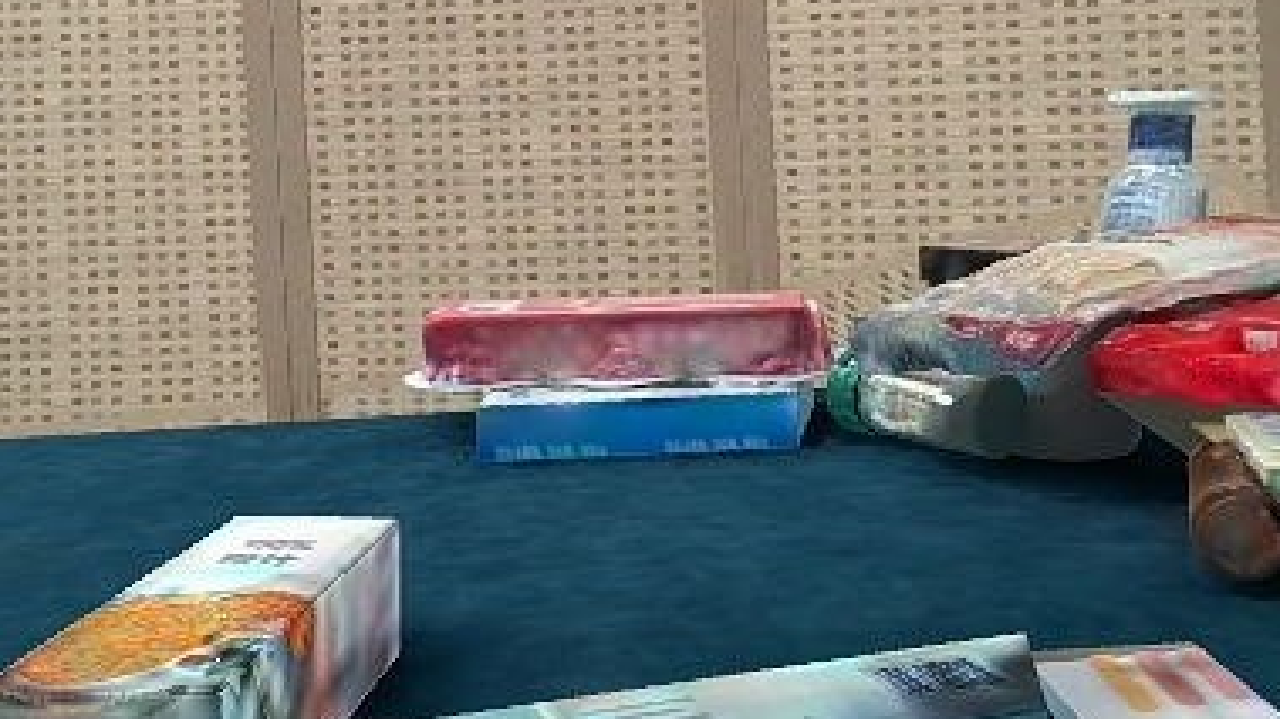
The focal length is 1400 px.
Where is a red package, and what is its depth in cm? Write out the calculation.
Location: (785, 329)
Endpoints: (426, 348), (827, 337)
Apparent span = √((827 - 426)² + (348 - 337)²) = 401 px
Actual span ≈ 19.6 cm
Distance from the camera = focal length × actual span / apparent span = 1400 × 19.6 / 401 = 68.4 cm
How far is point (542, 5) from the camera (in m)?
1.438
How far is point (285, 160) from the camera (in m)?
1.486
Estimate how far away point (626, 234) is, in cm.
143.3
